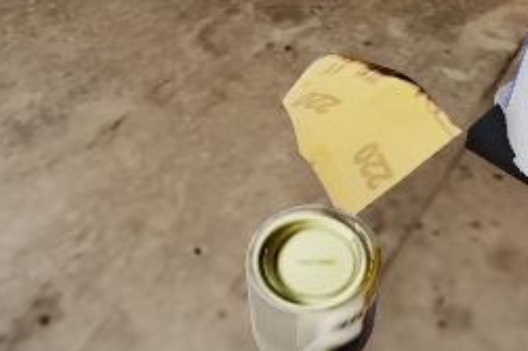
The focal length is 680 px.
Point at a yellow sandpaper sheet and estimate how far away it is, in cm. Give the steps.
Position in the image: (352, 114)
Opposite edges: (307, 159), (411, 77)
Span in the image = sqrt((411 - 307)**2 + (159 - 77)**2) = 132 px
Physical span ~ 10.7 cm
Depth = focal length * physical span / span in the image = 680 * 10.7 / 132 = 55.1 cm
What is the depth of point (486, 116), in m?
0.587
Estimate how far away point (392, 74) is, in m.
0.559
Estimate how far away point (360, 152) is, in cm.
53.3
